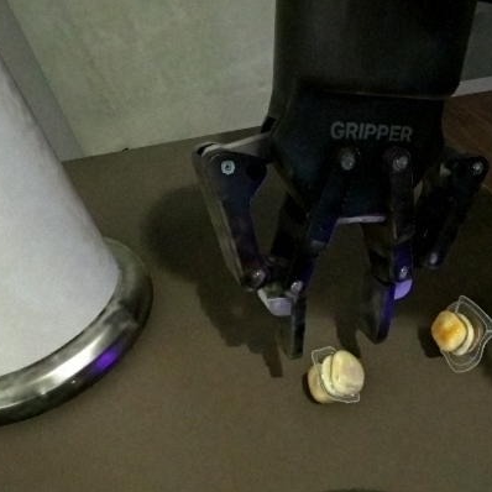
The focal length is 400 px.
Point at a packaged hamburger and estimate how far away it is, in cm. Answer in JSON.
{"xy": [467, 331], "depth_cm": 23.6}
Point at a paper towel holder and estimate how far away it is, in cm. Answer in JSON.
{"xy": [22, 396], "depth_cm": 24.3}
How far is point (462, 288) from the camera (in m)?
0.301
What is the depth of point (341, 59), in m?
0.131
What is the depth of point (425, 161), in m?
0.181
